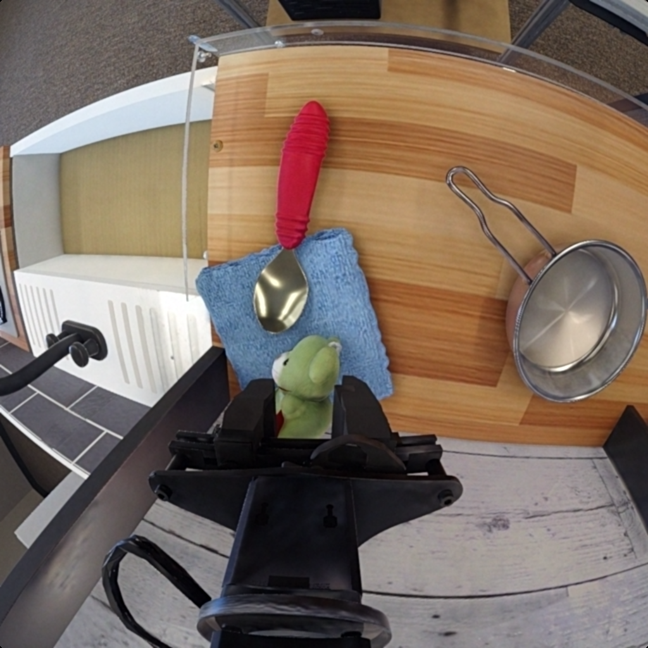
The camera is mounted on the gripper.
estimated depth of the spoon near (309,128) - 140 millimeters.
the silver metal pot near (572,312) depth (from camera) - 153 millimeters.
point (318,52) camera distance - 131 millimeters.
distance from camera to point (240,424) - 99 millimeters.
